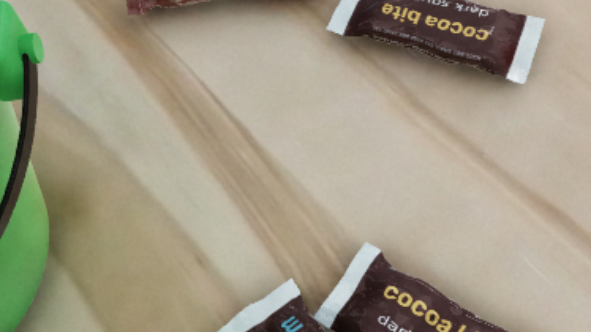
Of the two, the surface at (359, 299) and the surface at (13, 73), which is closest to the camera?
(1) the surface at (13, 73)
(2) the surface at (359, 299)
Answer:
(1) the surface at (13, 73)
What is the true 3D distance from the surface at (430, 0) to the surface at (13, 73)?
(1) 13 in
(2) 23 in
(3) 7 in
Answer:
(3) 7 in
How far into the scene is the surface at (574, 117), counting from the camera?
(1) 13 in
(2) 28 in
Answer:
(1) 13 in
